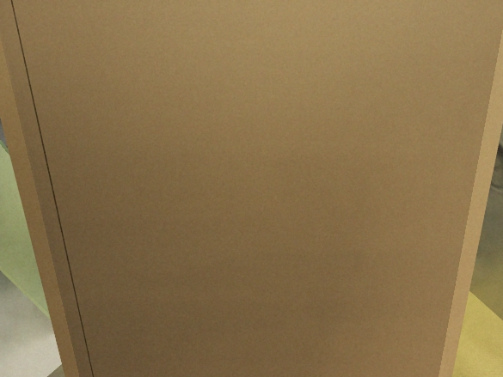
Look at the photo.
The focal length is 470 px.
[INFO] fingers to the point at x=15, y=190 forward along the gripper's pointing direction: 5.7 in
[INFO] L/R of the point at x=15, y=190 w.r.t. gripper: left
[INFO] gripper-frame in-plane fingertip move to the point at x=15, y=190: 5.1 in left, 1.1 in down
